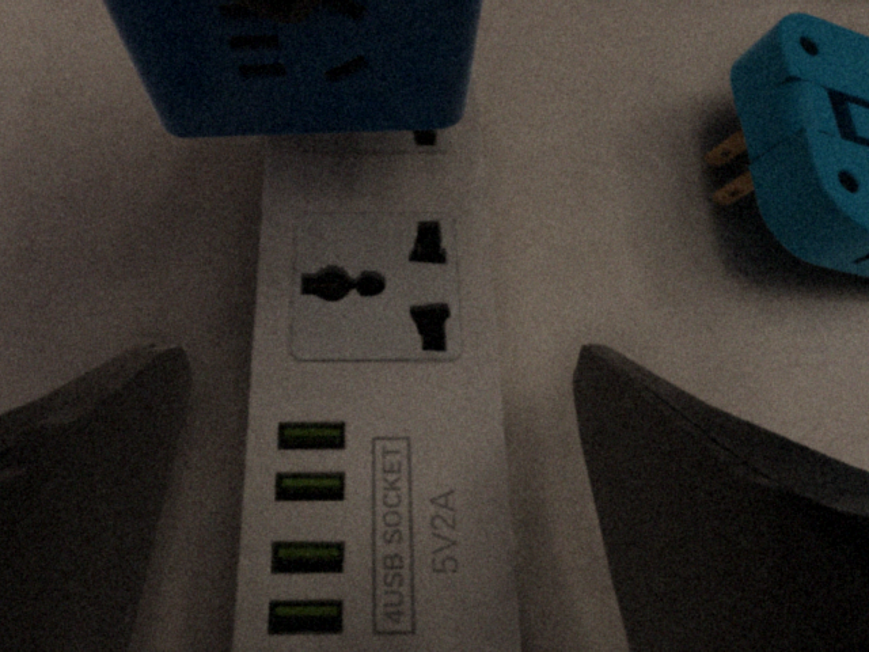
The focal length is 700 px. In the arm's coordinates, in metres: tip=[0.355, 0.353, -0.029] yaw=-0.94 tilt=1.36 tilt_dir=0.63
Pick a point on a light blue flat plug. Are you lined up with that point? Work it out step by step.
Light blue flat plug: at (847, 156)
Going straight down, the gripper lands at: (372, 357)
Error right in the picture ≈ 0.108 m
Error up in the picture ≈ 0.046 m
Picture right, in the arm's axes = (cos(yaw), sin(yaw)) = (cos(-0.94), sin(-0.94)) = (0.590, -0.808)
Picture up, in the arm's axes = (-sin(yaw), cos(yaw)) = (0.808, 0.590)
Move = error right * picture right + error up * picture up = 0.108 * (0.590, -0.808) + 0.046 * (0.808, 0.590) = (0.101, -0.060) m
New position = tip + move = (0.355, 0.353) + (0.101, -0.060) = (0.456, 0.293) m
Distance to move = sqrt(0.101^2 + (-0.060)^2) = 0.117 m
Lined up (within 0.02 m)? 0.117 >= 0.02, so no
